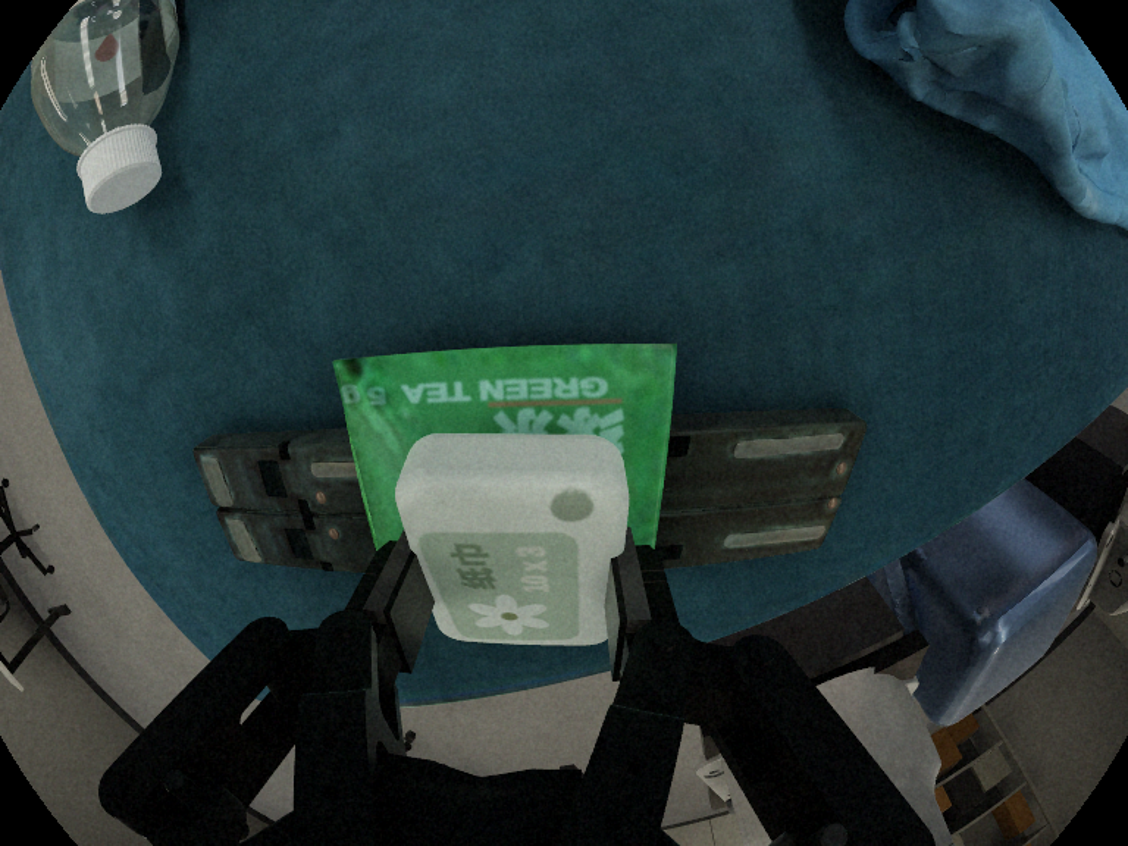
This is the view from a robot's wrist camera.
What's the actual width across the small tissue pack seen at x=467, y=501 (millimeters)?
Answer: around 52 millimeters
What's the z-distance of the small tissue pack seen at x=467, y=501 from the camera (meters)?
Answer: around 0.091 meters
